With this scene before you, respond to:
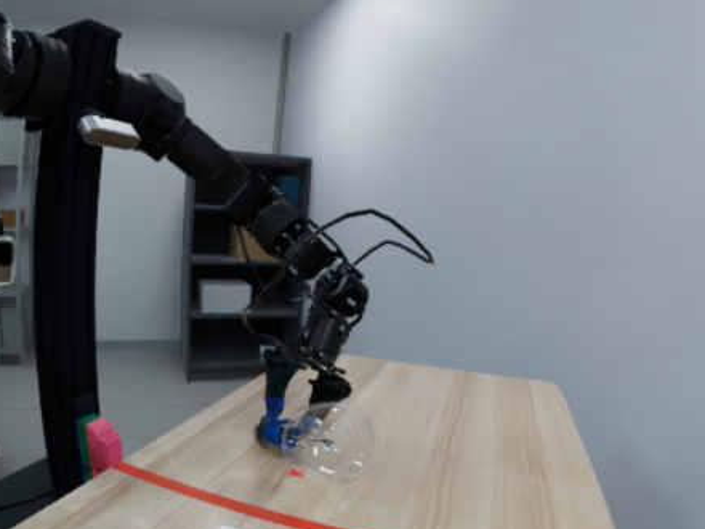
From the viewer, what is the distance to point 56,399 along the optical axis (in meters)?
0.512

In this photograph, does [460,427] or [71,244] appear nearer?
[71,244]

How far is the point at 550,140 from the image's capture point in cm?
123.4

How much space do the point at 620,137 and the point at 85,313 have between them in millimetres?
1146

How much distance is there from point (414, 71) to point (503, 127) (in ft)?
2.150

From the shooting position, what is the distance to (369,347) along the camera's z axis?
7.239 feet

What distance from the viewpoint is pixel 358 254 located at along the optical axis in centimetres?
235.0

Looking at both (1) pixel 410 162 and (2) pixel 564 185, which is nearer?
(2) pixel 564 185

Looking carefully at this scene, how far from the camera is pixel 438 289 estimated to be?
172.0cm

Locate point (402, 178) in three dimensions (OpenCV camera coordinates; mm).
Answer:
(207, -355, 1975)

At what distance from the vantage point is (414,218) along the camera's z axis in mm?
1887

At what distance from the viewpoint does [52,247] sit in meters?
0.497

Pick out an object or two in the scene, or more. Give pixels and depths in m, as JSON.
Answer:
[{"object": "clear glass container", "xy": [321, 443], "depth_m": 0.497}]

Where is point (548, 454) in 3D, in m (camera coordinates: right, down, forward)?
(0.293, 0.277, 0.639)

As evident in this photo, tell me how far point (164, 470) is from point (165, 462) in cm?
2.1

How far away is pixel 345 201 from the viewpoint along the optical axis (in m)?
2.514

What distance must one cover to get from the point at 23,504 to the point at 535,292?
1.325 metres

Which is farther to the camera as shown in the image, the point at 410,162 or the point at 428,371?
the point at 410,162
